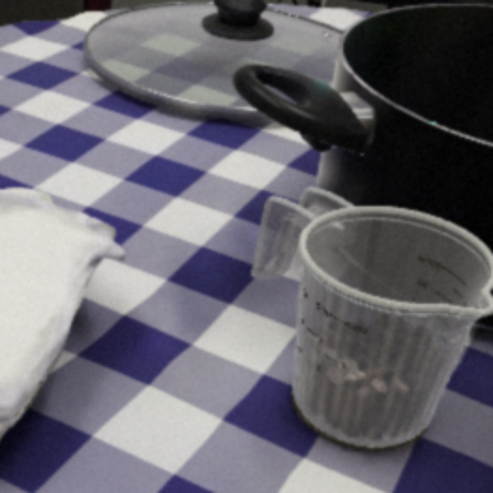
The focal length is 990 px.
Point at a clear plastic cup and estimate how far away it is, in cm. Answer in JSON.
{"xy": [392, 375], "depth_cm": 41.2}
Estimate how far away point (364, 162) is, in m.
0.529
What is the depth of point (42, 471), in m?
0.417
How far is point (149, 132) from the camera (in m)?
0.704
